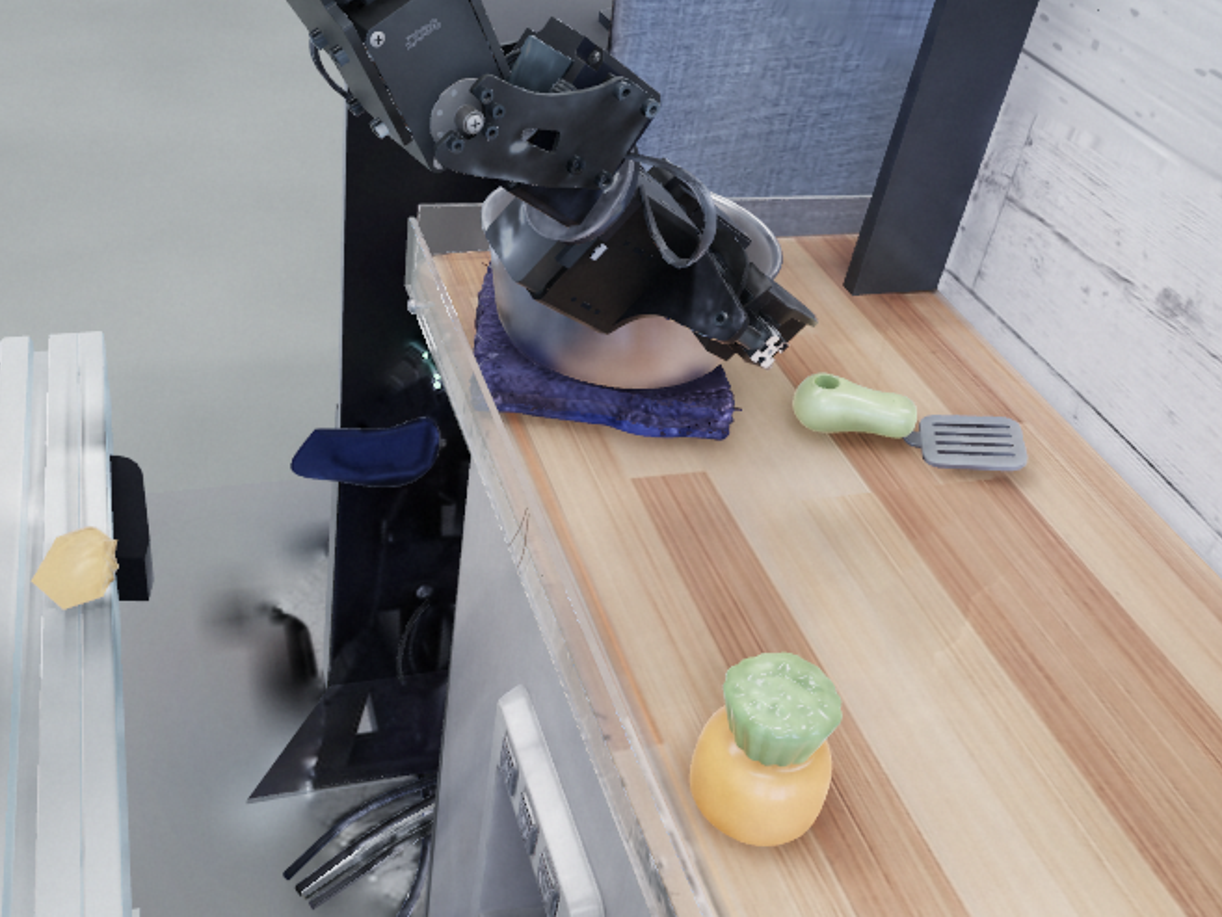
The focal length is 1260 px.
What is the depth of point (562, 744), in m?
0.49
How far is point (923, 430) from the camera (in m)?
0.51
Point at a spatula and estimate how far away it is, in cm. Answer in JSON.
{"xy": [821, 397], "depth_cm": 49.4}
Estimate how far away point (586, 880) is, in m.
0.46
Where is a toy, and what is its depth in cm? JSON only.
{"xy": [765, 776], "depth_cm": 33.6}
